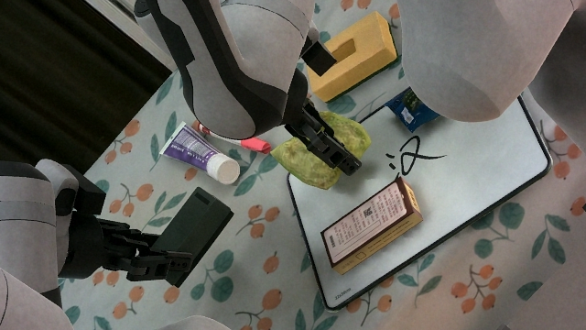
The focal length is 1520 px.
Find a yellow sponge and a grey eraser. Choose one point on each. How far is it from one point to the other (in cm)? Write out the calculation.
Yellow sponge: pixel (352, 57), depth ~ 183.4 cm
Grey eraser: pixel (195, 230), depth ~ 173.6 cm
Difference in the image plane ~ 27.6 cm
Depth difference = 183.4 - 173.6 = 9.8 cm
Total distance = sqrt(difference in the image plane**2 + depth difference**2) = sqrt(27.6**2 + 9.8**2) = 29.3 cm
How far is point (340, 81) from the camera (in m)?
1.838
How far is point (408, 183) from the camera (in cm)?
170.2
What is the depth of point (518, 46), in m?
1.207
